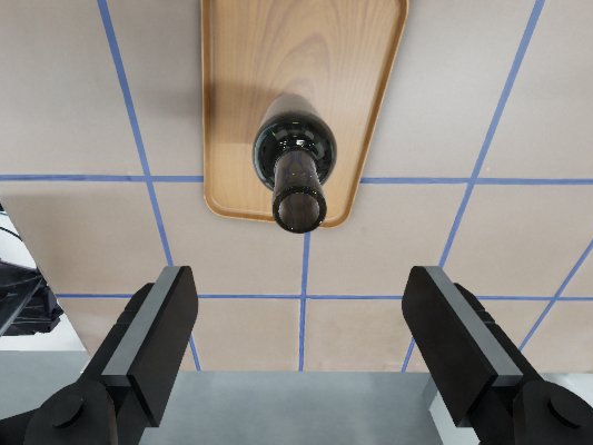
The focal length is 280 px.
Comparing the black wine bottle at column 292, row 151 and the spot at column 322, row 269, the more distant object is the spot at column 322, row 269.
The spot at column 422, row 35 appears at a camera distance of 323 millimeters.
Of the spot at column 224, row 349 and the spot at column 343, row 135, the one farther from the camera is the spot at column 224, row 349.
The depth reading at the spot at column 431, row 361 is 80 millimeters.
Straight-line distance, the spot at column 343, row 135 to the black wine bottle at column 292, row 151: 204 millimeters.
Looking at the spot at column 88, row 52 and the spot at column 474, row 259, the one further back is the spot at column 474, row 259.
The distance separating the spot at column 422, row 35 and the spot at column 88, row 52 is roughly 390 millimeters.
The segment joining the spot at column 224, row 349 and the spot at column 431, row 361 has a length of 610 millimeters.
